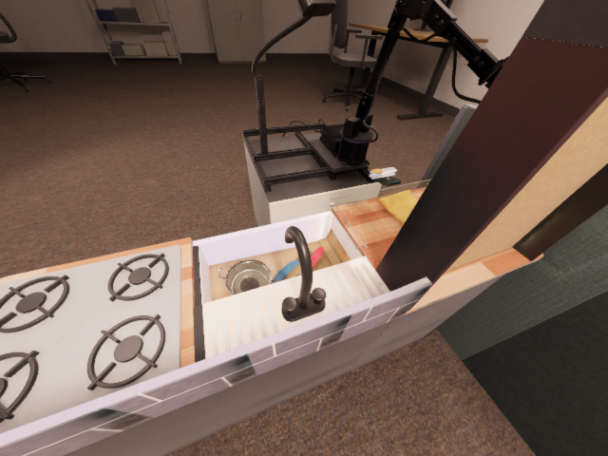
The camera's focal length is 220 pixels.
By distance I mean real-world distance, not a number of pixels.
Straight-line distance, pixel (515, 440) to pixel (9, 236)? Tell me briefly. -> Just about 2232 millimetres.
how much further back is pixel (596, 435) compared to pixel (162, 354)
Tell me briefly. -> Pixel (596, 435) is 209 millimetres farther back.
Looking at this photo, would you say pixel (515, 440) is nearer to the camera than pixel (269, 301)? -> no
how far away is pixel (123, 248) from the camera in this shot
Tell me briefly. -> 1080 millimetres or so.
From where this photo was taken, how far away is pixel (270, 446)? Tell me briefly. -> About 628 millimetres from the camera.
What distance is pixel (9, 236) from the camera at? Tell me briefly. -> Depth: 1096 millimetres.
